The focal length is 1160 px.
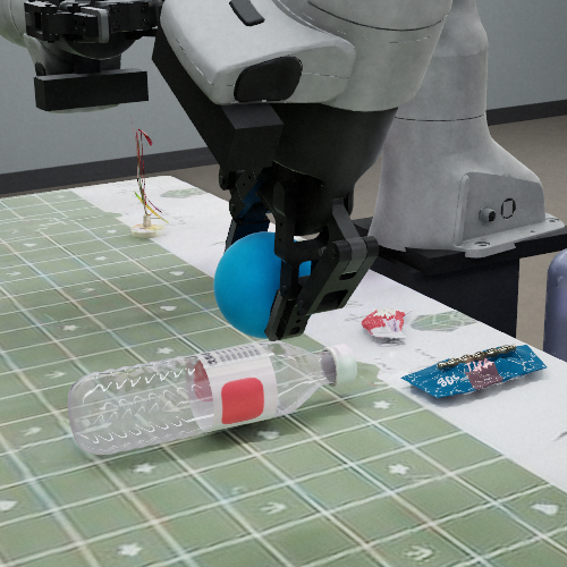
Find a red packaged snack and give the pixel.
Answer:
(394, 319)

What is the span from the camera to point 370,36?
1.700 feet

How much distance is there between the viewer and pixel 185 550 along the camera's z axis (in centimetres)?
70.4

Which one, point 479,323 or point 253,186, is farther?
point 479,323

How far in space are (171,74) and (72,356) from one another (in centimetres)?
48.8

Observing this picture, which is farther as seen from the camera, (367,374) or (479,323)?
(479,323)

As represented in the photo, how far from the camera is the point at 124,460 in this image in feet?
2.682

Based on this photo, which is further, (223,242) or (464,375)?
(223,242)

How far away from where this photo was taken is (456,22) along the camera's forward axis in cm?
119.8

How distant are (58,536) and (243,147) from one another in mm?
319

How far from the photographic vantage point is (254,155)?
53.3cm

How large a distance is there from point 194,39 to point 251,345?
37.8 centimetres

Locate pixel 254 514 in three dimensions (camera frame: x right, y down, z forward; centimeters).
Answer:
(-1.9, 14.8, 74.3)

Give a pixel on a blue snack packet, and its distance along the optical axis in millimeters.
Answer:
(505, 366), 928 millimeters

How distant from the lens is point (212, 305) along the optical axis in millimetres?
1123

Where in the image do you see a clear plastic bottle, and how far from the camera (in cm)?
(150, 405), 80.7 cm

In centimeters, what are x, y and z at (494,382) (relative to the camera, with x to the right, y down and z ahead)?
(16.7, 7.8, 91.1)

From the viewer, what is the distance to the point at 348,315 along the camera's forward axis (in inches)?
42.83

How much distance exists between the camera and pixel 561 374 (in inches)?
37.23

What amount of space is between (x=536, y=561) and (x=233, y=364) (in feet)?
0.874
